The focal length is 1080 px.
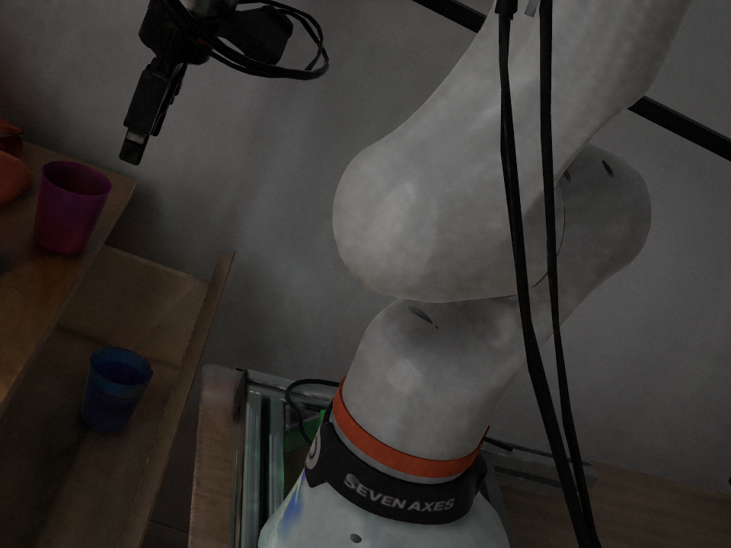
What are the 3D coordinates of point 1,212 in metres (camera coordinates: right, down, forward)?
(-0.406, -0.068, 1.192)

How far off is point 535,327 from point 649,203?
0.121 m

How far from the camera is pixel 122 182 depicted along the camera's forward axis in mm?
1367

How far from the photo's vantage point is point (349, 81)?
135.8 centimetres

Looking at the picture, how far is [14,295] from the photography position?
1066mm

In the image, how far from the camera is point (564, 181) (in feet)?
2.295

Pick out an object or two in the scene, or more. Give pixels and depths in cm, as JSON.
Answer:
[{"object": "blue cup", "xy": [120, 399], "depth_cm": 125.9}, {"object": "magenta cup", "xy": [65, 195], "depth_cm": 111.8}]

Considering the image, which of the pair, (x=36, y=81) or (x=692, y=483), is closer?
(x=36, y=81)

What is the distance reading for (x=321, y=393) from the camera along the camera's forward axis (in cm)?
110.0

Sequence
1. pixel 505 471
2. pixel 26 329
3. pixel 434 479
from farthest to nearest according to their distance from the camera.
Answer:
pixel 505 471, pixel 26 329, pixel 434 479

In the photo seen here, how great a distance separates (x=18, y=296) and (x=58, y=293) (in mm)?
44

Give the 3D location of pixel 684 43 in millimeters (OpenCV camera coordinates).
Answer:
(384, -278, 1314)

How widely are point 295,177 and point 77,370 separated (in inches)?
14.81

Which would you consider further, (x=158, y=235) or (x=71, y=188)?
(x=158, y=235)

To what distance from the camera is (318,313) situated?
151.6 cm

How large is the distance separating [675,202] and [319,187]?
46.2 cm

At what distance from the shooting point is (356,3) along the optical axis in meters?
1.312

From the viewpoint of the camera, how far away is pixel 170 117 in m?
1.393
